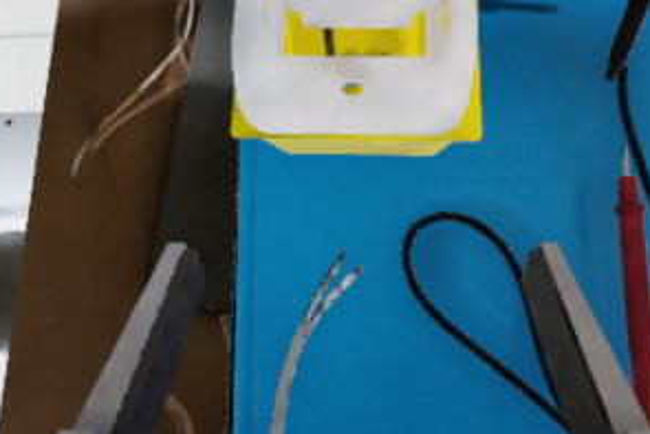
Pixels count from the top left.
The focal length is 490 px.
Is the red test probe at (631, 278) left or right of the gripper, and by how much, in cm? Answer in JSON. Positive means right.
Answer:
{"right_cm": 8.9}
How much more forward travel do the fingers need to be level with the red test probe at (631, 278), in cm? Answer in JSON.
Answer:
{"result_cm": 2.3}
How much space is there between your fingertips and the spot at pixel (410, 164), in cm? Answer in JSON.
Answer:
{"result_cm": 6.5}
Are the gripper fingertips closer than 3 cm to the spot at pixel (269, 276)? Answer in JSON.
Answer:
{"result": false}
